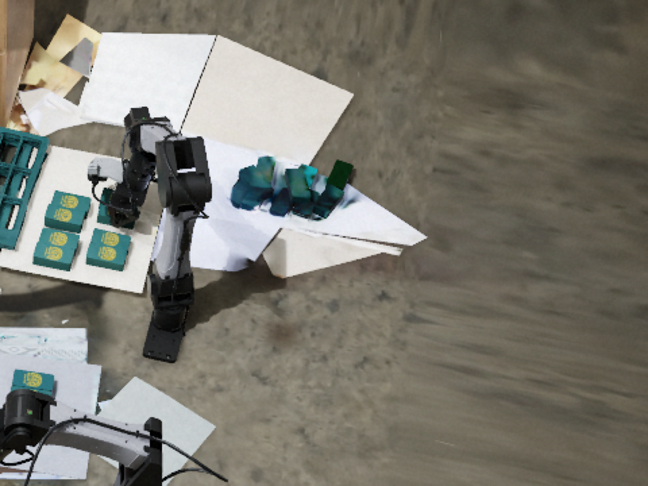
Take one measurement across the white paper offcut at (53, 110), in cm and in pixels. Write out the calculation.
Real span: about 12.4 cm
Opposite edges: (27, 113), (82, 107)
Span in the image = sqrt((82 - 27)^2 + (113 - 107)^2) = 55 px
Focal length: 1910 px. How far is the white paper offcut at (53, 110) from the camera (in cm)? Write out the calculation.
Depth = focal length * real span / span in the image = 1910 * 12.4 / 55 = 430.6 cm
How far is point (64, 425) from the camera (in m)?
3.061
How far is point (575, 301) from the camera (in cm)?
405.2
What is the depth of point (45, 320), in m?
3.849
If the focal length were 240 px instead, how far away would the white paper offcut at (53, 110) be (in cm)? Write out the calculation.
Depth = focal length * real span / span in the image = 240 * 12.4 / 55 = 54.1 cm
